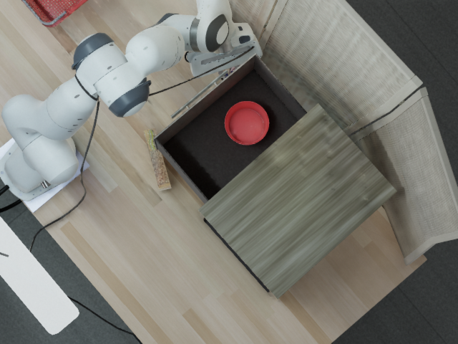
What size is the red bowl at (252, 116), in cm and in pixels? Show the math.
True span ≈ 11.7 cm
Opposite edges: (224, 122), (268, 122)
Apparent span = 268 − 224 = 44 px
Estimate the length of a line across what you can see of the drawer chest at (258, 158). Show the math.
True span ≈ 52.3 cm
Opposite edges: (198, 92), (336, 246)
Apparent span = √((336 − 198)² + (246 − 92)²) = 207 px
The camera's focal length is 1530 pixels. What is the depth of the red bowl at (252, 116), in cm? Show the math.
Distance from the camera = focal length × true span / apparent span = 1530 × 11.7 / 44 = 406.8 cm
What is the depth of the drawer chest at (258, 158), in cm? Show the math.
Distance from the camera = focal length × true span / apparent span = 1530 × 52.3 / 207 = 386.6 cm
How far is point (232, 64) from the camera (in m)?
4.190
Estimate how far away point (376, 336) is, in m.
5.076
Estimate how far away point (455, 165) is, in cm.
513.8
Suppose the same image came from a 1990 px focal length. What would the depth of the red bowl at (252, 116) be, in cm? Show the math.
Distance from the camera = focal length × true span / apparent span = 1990 × 11.7 / 44 = 529.2 cm
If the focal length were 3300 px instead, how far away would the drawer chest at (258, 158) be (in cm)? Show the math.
Distance from the camera = focal length × true span / apparent span = 3300 × 52.3 / 207 = 833.8 cm
